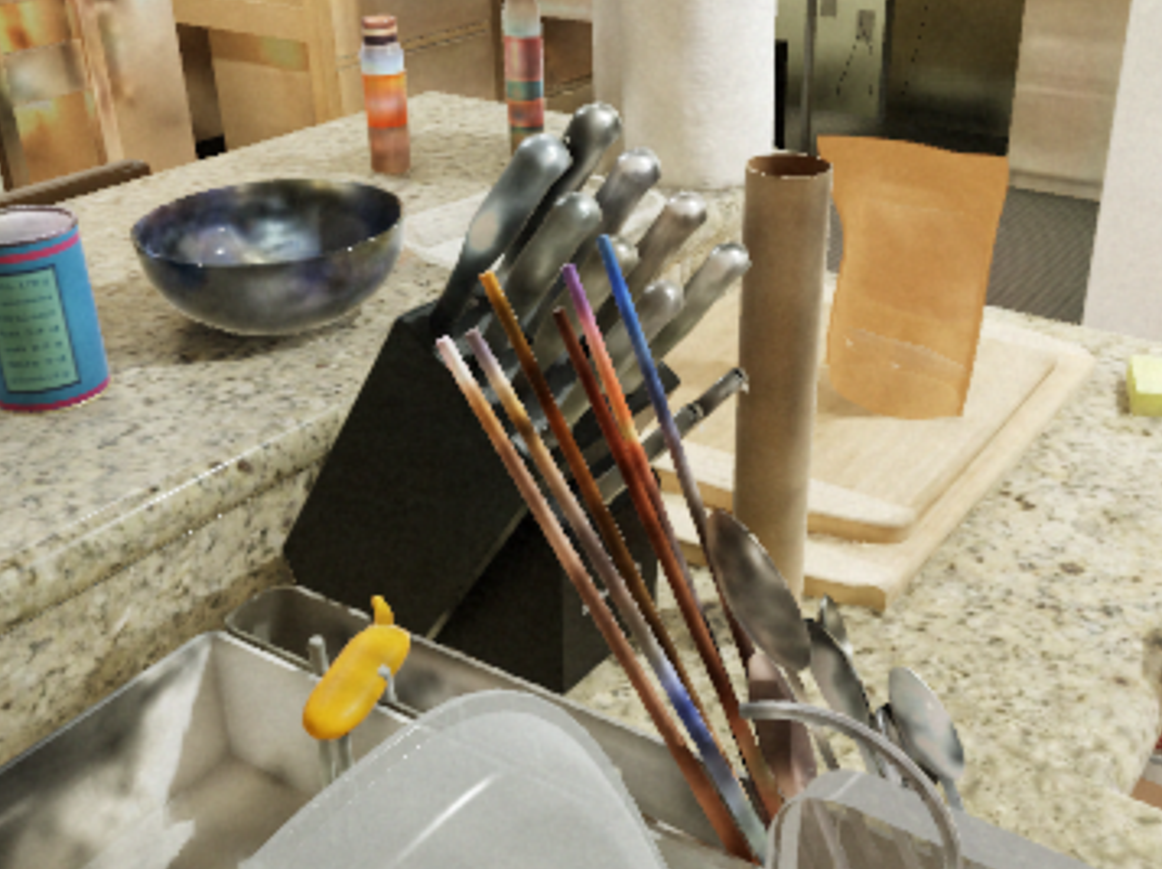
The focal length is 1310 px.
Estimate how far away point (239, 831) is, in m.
0.62
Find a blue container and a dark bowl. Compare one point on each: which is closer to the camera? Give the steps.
Blue container: pixel (8, 301), depth: about 76.2 cm
Dark bowl: pixel (297, 275), depth: about 84.2 cm
Depths: 76.2 < 84.2
Closer: blue container
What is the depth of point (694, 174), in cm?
115.5
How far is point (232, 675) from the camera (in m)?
0.64
